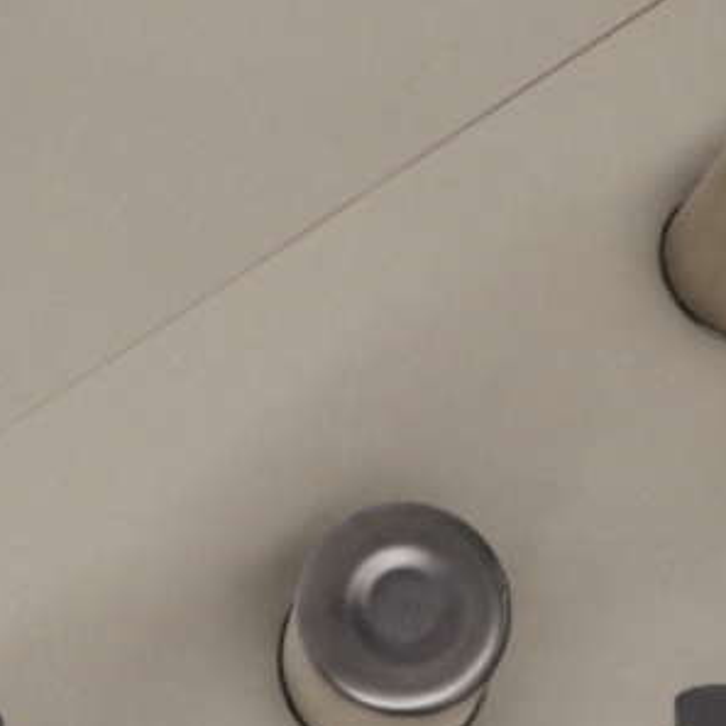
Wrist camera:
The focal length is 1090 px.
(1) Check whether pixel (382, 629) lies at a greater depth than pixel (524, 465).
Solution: No.
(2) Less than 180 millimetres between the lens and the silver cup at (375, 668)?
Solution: No.
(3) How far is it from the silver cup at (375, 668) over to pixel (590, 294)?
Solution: About 170 millimetres.
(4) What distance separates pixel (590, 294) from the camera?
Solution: About 355 millimetres.
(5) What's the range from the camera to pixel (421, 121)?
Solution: About 379 millimetres.
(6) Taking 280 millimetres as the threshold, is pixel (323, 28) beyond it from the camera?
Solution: Yes.
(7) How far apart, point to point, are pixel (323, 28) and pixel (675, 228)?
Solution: About 144 millimetres.
